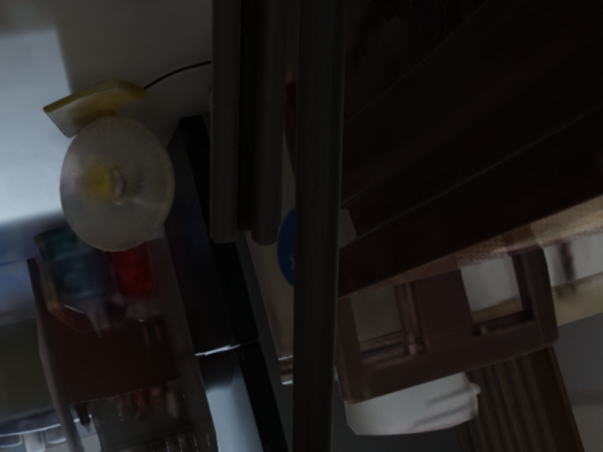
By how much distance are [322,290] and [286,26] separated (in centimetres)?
9.3

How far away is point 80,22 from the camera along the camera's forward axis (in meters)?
1.933

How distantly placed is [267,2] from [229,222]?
5.0 centimetres

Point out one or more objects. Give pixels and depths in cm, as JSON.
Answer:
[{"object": "chopstick", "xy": [324, 120], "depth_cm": 10.4}]

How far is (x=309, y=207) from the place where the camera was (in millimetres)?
106

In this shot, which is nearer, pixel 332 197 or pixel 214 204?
pixel 332 197

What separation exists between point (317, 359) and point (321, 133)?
0.028 metres

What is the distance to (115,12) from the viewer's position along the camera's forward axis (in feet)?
6.328

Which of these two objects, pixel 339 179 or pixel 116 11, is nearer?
pixel 339 179

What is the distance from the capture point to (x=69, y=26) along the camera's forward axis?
1938 millimetres

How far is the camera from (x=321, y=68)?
10.3 centimetres

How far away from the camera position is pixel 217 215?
0.199 m

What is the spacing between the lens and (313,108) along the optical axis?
0.104 meters

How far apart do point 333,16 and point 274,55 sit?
0.085 meters

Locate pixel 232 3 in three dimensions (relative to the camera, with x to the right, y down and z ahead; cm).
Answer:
(-1.4, -4.6, 18.2)

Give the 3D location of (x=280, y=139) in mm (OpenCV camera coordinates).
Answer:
(-5, -19, 194)

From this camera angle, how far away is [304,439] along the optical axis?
0.110m

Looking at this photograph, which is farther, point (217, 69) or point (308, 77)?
point (217, 69)
